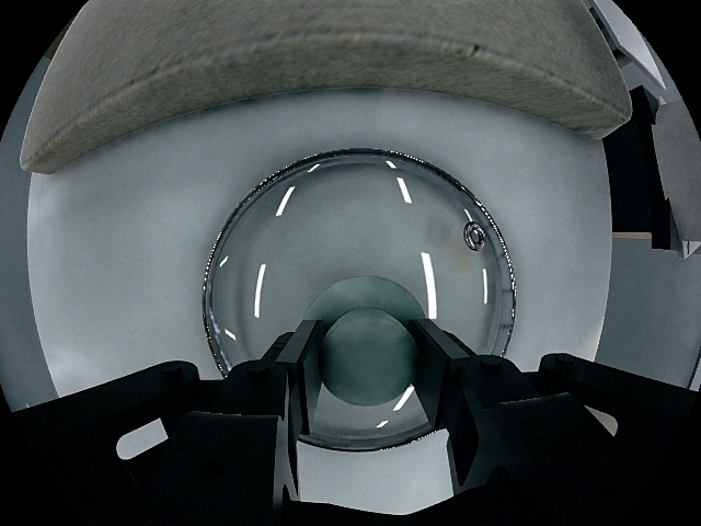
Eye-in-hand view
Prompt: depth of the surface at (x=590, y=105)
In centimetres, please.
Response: 7.7

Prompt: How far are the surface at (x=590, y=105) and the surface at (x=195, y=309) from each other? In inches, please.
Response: 10.1

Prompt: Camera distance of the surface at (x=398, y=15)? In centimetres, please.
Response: 6.9

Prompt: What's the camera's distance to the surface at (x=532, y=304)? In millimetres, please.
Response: 125

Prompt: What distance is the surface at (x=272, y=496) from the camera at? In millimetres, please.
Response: 14

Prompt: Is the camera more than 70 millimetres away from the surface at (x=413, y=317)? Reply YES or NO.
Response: YES

